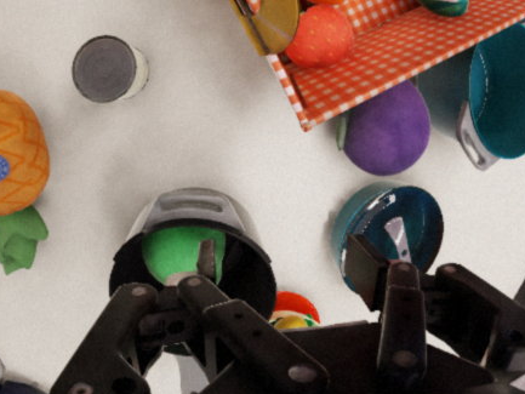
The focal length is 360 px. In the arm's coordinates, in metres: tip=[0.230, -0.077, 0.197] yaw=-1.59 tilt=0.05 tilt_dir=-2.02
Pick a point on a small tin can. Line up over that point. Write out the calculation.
Small tin can: pixel (123, 78)
Where the gripper would land: (243, 179)
Offset right in the picture ≈ -0.085 m
Offset up in the picture ≈ 0.085 m
Picture right, in the arm's axes = (cos(yaw), sin(yaw)) = (cos(-1.59), sin(-1.59)) = (-0.019, -1.000)
Picture up, in the arm's axes = (-sin(yaw), cos(yaw)) = (1.000, -0.019)
Move = offset right × picture right + offset up × picture up = -0.085 × (-0.019, -1.000) + 0.085 × (1.000, -0.019) = (0.087, 0.083) m
Target = tip + move = (0.230, -0.077) + (0.087, 0.083) = (0.317, 0.006) m
Distance to move = √(0.087² + 0.083²) = 0.120 m
Lined up before moving (within 0.02 m)? 0.120 ≥ 0.02, so no
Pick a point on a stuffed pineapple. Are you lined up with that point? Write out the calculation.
Stuffed pineapple: pixel (15, 150)
Where the gripper would land: (243, 179)
Offset right in the picture ≈ -0.161 m
Offset up in the picture ≈ 0.044 m
Picture right, in the arm's axes = (cos(yaw), sin(yaw)) = (cos(-1.59), sin(-1.59)) = (-0.019, -1.000)
Picture up, in the arm's axes = (-sin(yaw), cos(yaw)) = (1.000, -0.019)
Move = offset right × picture right + offset up × picture up = -0.161 × (-0.019, -1.000) + 0.044 × (1.000, -0.019) = (0.047, 0.160) m
Target = tip + move = (0.230, -0.077) + (0.047, 0.160) = (0.277, 0.083) m
Distance to move = √(0.047² + 0.160²) = 0.167 m
Lined up (within 0.02 m)? 0.167 ≥ 0.02, so no
